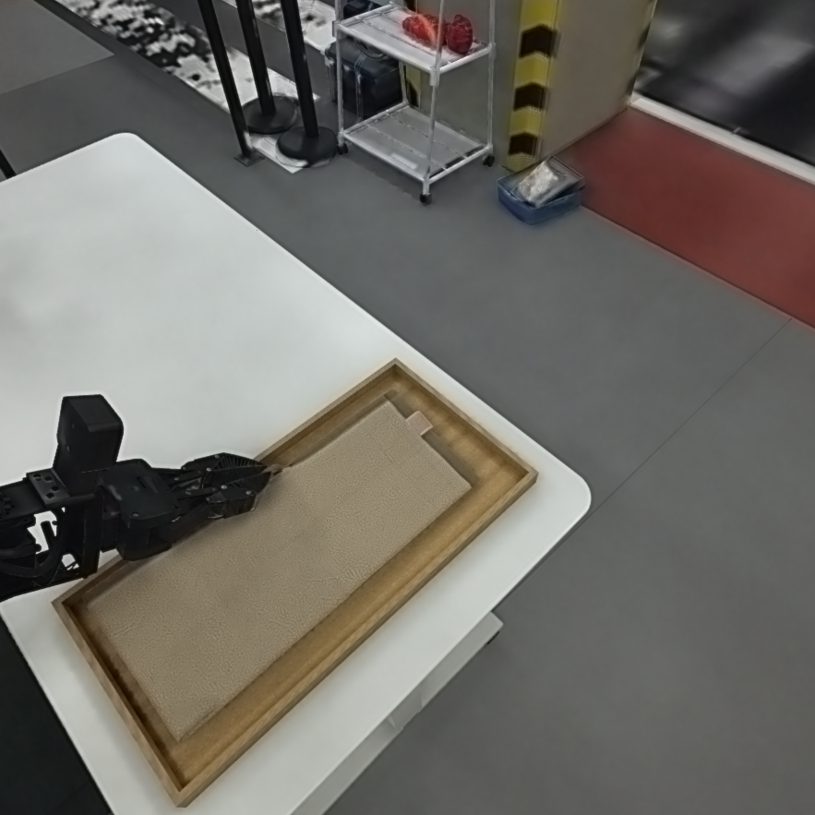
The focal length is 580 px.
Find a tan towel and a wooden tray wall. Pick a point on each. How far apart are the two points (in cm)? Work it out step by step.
Tan towel: pixel (156, 618), depth ≈ 57.6 cm
Wooden tray wall: pixel (213, 767), depth ≈ 53.3 cm
Offset in the image plane ≈ 14.5 cm
Depth offset = 57.6 - 53.3 = 4.3 cm
Distance = √(offset in the image plane² + depth offset²) = √(14.5² + 4.3²) = 15.1 cm
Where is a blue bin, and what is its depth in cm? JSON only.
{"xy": [511, 202], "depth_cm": 228.3}
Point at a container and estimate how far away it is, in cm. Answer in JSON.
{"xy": [540, 202], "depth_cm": 227.1}
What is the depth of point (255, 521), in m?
0.639
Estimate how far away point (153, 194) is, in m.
1.058
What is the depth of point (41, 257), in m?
0.964
